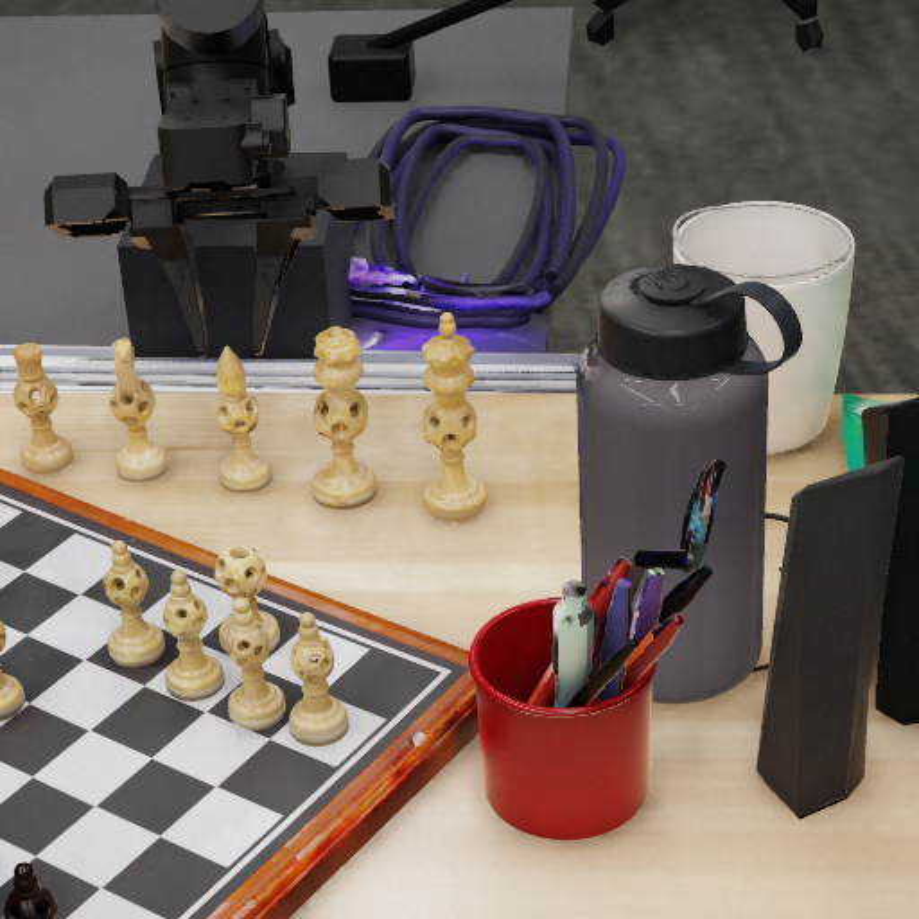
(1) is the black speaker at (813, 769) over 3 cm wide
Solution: yes
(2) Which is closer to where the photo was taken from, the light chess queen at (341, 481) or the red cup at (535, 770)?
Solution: the red cup
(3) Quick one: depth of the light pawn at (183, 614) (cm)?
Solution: ~116 cm
